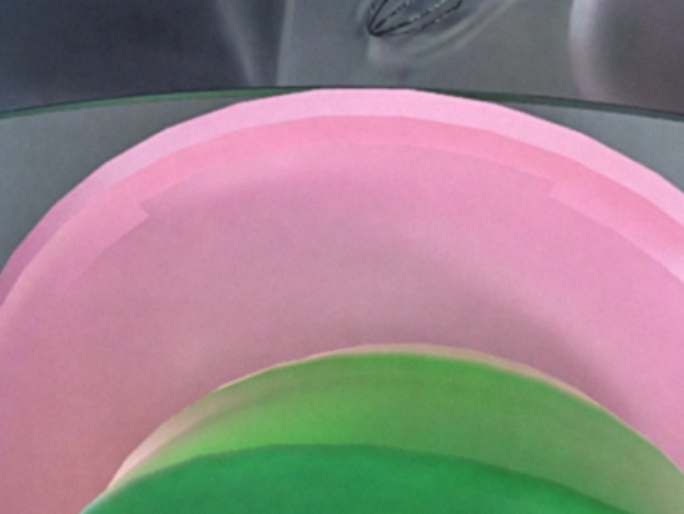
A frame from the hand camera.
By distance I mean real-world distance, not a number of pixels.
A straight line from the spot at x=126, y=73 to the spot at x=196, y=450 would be 22cm long.
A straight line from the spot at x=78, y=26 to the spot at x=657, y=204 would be 21cm long.
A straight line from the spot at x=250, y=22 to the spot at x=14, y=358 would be 29cm long.
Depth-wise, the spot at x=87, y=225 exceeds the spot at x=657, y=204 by 2cm.
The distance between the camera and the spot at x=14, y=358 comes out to 11cm.
